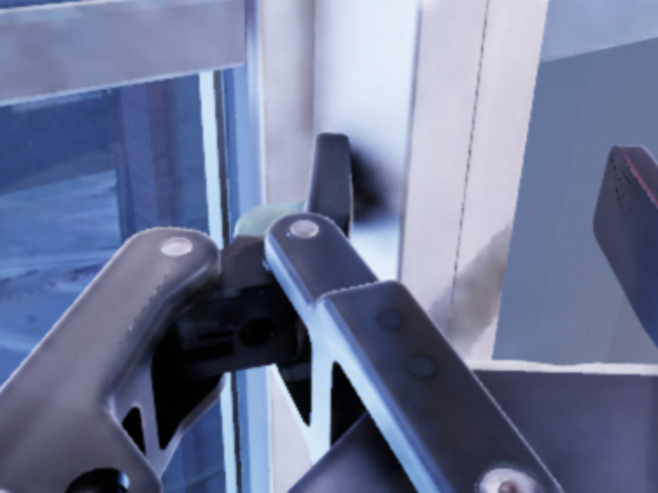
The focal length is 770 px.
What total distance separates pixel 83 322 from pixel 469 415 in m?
0.049

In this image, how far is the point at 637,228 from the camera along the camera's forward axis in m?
0.143

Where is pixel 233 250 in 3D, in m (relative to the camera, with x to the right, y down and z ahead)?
(-0.015, 0.001, 0.124)

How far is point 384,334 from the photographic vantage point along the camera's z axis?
91 mm

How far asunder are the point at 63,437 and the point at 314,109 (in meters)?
0.100

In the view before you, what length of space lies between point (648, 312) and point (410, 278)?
4.6 cm

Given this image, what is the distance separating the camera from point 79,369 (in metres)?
0.091

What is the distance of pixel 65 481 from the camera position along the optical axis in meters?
0.078

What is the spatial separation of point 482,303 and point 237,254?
0.072 meters

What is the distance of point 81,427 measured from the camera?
8.4cm

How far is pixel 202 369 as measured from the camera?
0.120 meters

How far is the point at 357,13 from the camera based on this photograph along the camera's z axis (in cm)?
14.1

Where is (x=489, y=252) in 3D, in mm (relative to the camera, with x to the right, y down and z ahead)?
(35, 1, 167)

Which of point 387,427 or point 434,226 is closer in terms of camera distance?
point 387,427

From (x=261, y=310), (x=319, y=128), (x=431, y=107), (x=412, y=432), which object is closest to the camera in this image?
(x=412, y=432)

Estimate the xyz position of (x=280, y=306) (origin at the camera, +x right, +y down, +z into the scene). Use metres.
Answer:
(-0.007, 0.009, 0.118)

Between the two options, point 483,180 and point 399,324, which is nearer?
point 399,324

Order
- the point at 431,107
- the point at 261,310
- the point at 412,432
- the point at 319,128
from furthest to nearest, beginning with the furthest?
the point at 319,128 → the point at 431,107 → the point at 261,310 → the point at 412,432

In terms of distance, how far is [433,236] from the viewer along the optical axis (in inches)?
6.07

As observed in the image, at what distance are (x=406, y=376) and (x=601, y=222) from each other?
0.095 m

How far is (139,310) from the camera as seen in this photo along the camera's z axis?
101 millimetres

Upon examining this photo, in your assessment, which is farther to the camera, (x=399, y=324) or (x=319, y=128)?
(x=319, y=128)
